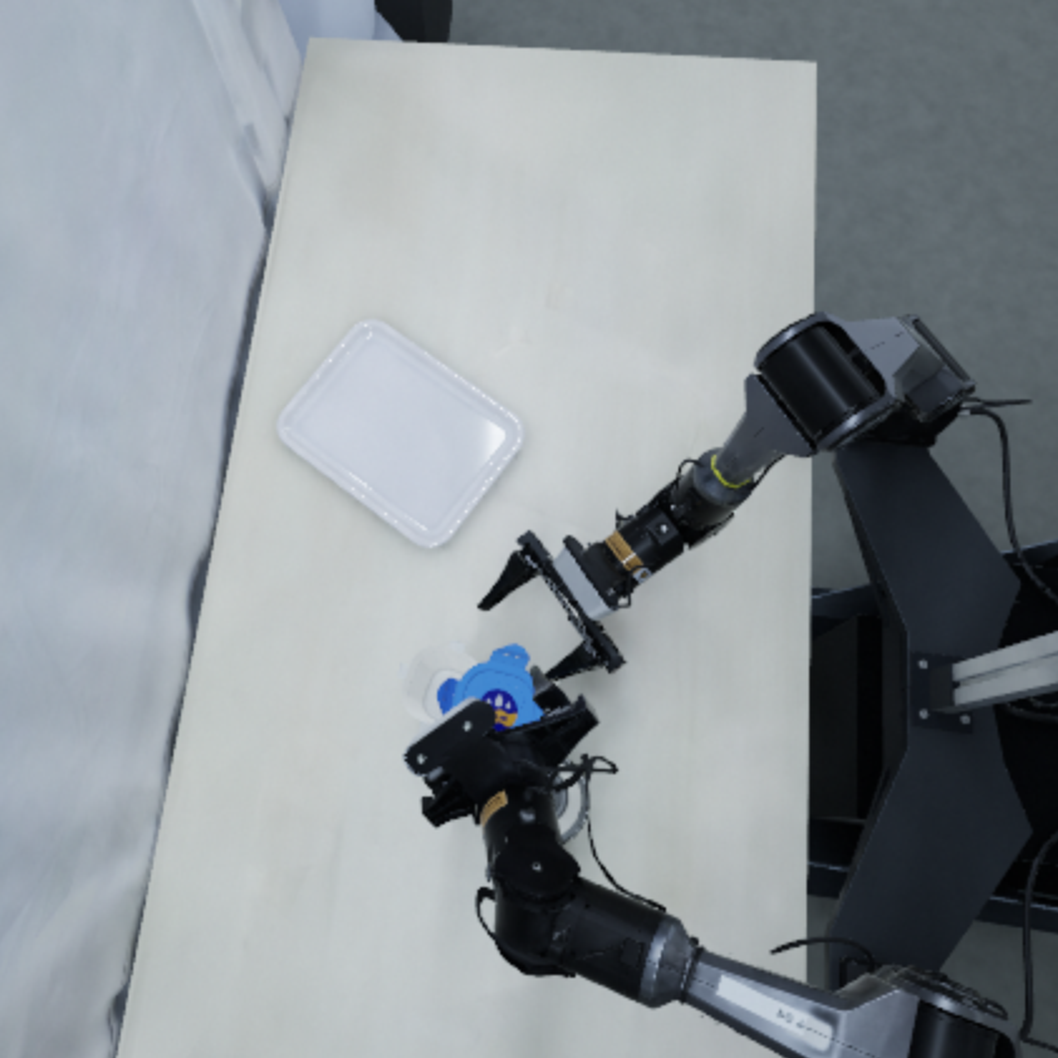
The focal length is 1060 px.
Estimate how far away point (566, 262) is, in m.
1.324
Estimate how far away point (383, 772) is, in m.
1.148
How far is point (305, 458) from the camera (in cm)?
125.8
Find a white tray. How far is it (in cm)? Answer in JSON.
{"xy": [370, 428], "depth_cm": 127.3}
